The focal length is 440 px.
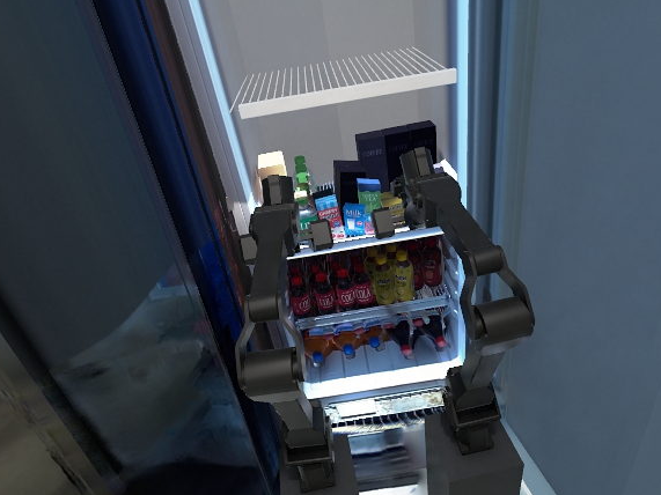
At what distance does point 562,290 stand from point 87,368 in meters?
0.961

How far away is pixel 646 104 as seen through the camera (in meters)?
0.491

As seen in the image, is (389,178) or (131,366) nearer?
(131,366)

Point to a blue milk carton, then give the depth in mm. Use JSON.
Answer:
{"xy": [354, 226], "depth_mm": 1039}

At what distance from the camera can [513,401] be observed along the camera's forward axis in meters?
1.021

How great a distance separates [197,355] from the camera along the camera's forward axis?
0.967 m

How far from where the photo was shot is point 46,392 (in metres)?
0.997

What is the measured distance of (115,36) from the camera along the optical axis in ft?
2.100

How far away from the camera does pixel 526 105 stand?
0.702m

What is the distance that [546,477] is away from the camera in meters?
0.952

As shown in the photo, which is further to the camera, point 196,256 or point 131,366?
point 131,366

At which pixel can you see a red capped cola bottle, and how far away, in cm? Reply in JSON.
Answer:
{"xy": [347, 295], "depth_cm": 117.1}

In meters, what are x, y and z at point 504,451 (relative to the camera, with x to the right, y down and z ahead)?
(0.321, 0.377, 0.806)

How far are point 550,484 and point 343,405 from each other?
54.6 cm

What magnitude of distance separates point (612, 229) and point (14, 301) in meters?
1.043

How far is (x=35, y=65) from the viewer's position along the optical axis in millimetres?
659

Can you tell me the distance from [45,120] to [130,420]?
0.702 metres

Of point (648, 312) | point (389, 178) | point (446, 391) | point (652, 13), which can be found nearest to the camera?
point (652, 13)

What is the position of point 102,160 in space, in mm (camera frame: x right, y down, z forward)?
(-376, -144, 737)
